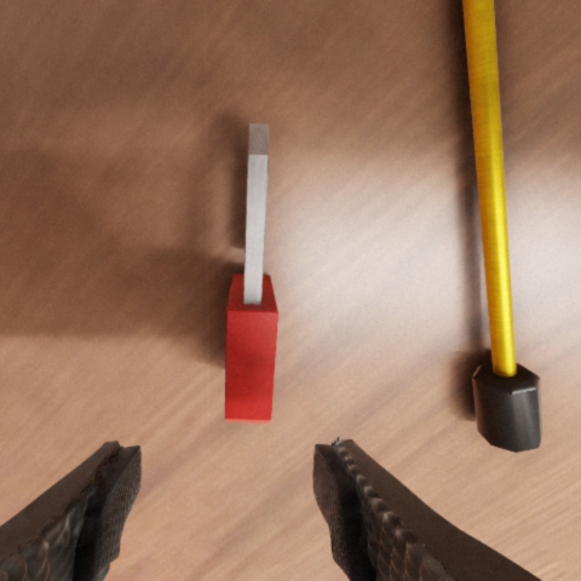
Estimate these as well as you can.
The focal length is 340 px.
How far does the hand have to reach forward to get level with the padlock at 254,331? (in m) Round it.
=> Around 0.03 m forward.
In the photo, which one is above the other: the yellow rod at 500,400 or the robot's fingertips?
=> In the photo, the yellow rod at 500,400 is above the robot's fingertips.
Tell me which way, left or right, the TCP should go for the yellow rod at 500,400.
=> Right, no doubt.
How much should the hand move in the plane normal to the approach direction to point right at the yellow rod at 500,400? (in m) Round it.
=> It's 0.11 m right and 0.02 m down in the gripper's frame.
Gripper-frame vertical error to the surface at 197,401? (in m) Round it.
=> For the arm to point straight at the surface at 197,401, its up/down shift in the gripper's frame is 0.04 m down.
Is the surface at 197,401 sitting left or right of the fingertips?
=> Going by the photo, left.
